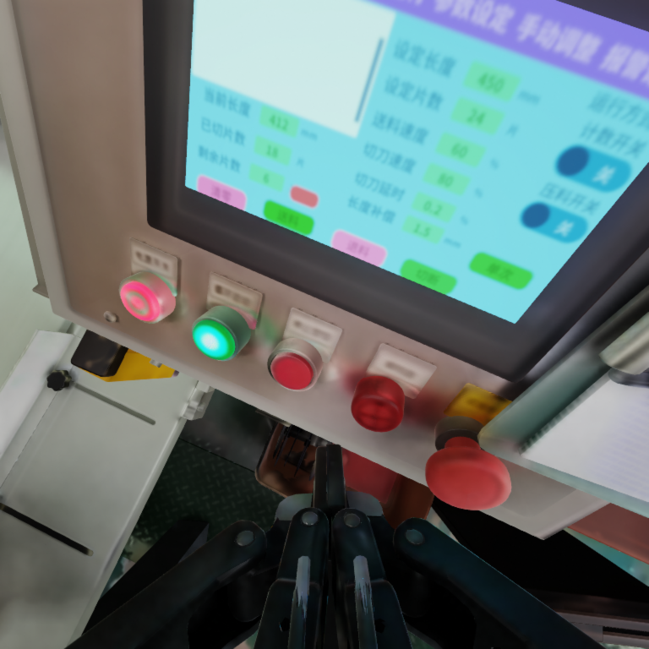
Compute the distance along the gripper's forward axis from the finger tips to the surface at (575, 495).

The surface at (575, 495) is 3.0 centimeters ahead.

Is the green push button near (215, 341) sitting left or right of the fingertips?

Left, I think.

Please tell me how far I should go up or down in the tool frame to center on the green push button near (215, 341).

You'd move 4.6 centimeters up.

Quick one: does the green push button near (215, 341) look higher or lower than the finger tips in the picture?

The green push button near (215, 341) is higher in the picture.

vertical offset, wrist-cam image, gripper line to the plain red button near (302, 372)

Jog 3.1 centimeters up.

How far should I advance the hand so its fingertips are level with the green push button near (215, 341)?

4.1 centimeters along the approach axis.

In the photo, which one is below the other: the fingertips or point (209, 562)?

In the photo, point (209, 562) is below the fingertips.

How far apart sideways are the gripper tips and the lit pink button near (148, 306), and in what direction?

Should be 10.4 centimeters left.

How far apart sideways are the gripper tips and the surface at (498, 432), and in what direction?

I'd say 8.3 centimeters right.

